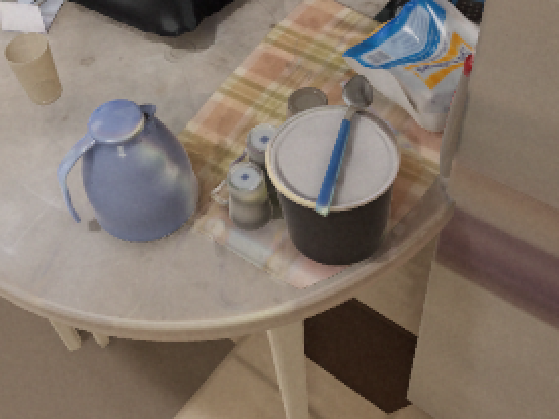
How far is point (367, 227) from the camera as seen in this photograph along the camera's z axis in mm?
871

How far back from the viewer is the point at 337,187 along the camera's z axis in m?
0.83

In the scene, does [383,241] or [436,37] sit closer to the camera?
[383,241]

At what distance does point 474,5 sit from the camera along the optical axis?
3.654 feet

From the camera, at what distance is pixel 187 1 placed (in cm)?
115.2

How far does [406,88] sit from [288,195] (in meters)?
0.28

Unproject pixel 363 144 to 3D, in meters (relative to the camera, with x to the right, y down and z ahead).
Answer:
(0.093, -0.073, 0.860)

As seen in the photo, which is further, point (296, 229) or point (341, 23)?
point (341, 23)

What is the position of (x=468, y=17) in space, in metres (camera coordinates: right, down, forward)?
(0.262, -0.271, 1.098)

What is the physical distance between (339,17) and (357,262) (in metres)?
0.45

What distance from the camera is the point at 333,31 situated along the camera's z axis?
3.828 feet

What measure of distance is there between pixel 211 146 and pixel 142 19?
0.27 meters

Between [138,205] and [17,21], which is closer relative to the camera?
[138,205]

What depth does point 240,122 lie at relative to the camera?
42.32 inches

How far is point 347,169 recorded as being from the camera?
2.763 ft

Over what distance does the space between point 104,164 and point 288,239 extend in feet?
0.83

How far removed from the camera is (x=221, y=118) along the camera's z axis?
1082mm

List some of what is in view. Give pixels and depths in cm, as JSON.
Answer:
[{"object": "white paper", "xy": [31, 23], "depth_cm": 121.1}, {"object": "black canister", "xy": [355, 225], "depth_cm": 85.6}, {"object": "lavender blue thermos jug", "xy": [150, 179], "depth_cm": 89.0}]
